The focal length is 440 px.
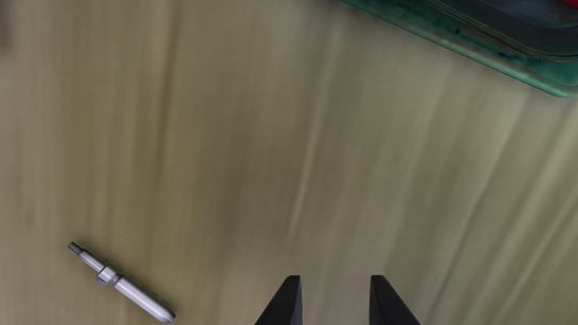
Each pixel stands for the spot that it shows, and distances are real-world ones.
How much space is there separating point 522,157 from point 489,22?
0.171ft

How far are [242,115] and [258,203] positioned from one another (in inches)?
1.35

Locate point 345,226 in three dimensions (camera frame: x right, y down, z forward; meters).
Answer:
(0.022, 0.024, 0.164)

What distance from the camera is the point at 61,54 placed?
151 mm

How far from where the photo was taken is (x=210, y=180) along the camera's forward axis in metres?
0.163

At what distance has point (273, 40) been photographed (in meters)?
0.140

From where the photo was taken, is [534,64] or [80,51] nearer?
[534,64]

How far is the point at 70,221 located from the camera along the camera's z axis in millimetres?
179

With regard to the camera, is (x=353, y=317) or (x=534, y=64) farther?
(x=353, y=317)

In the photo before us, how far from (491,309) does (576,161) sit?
68 mm

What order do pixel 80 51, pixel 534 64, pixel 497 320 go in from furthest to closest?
pixel 497 320, pixel 80 51, pixel 534 64

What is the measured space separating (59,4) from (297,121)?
8.3cm

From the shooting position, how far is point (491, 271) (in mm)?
164

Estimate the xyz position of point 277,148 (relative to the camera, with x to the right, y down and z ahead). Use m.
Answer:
(-0.004, -0.005, 0.155)

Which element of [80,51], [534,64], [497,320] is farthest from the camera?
[497,320]

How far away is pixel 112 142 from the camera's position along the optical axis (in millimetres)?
162

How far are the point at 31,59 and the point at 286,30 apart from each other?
0.086 meters

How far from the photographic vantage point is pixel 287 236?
0.169m

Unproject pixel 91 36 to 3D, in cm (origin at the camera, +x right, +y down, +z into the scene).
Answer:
(-6.3, -4.1, 14.8)

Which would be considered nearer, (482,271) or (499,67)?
(499,67)

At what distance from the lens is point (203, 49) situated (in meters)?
0.144

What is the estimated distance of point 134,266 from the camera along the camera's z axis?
184 mm

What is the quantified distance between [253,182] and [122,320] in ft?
0.303
